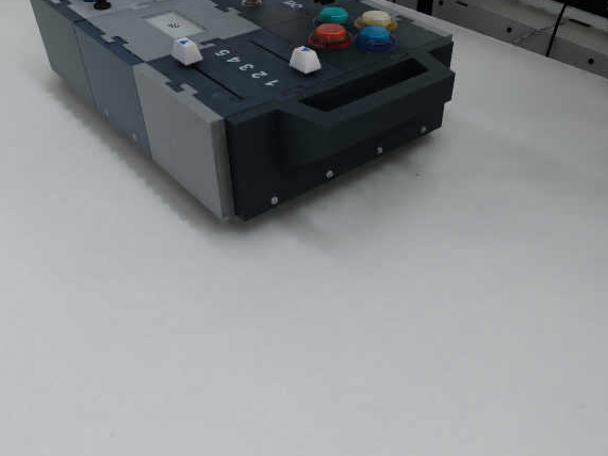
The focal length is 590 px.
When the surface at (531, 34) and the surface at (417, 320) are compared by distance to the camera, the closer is the surface at (417, 320).
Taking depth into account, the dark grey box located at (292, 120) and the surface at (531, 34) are 0.624 metres apart.
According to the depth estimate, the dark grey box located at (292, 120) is 0.369 metres from the camera.
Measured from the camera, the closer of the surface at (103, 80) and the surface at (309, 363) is the surface at (309, 363).
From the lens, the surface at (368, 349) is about 0.334 metres away.
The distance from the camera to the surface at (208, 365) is 0.329 metres.
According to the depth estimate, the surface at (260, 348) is 0.337 metres from the camera.
